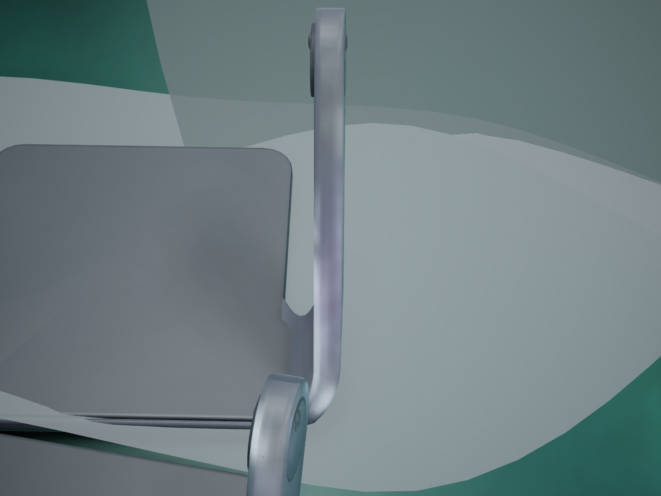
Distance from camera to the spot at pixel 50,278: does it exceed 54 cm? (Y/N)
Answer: Y
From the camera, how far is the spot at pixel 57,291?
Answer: 77.6 cm
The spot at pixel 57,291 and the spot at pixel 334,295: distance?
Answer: 12.3 cm
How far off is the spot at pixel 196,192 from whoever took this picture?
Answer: 81.3 cm
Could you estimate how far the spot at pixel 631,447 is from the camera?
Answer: 73.5 cm
